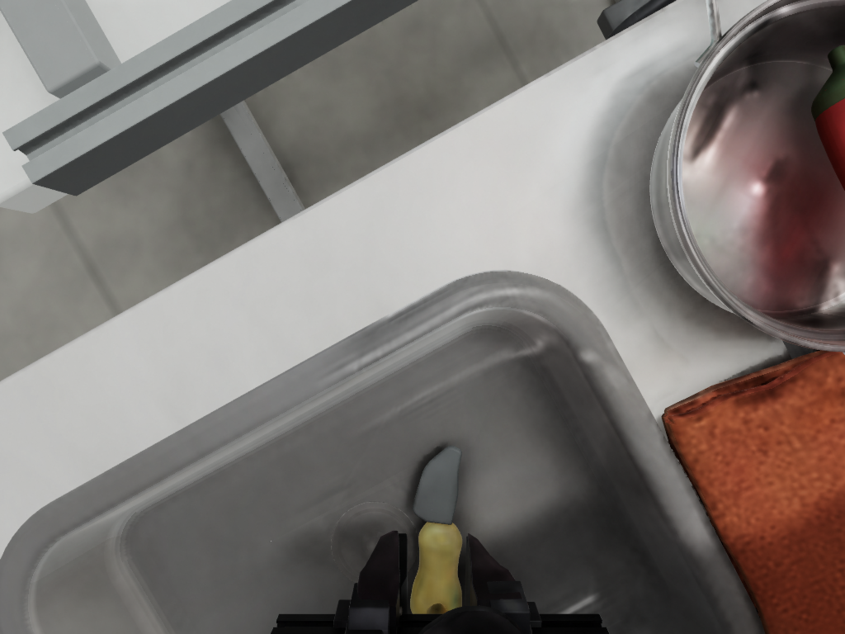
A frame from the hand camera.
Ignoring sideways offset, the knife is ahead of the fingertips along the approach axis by 0.4 inches.
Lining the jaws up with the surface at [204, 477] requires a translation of 3.7 inches to the left and 0.9 inches up.
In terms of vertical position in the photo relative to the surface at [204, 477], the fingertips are further down.
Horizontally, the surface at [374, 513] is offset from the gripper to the left.
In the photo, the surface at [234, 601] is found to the left of the gripper.
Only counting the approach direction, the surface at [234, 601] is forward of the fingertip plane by 0.9 inches.
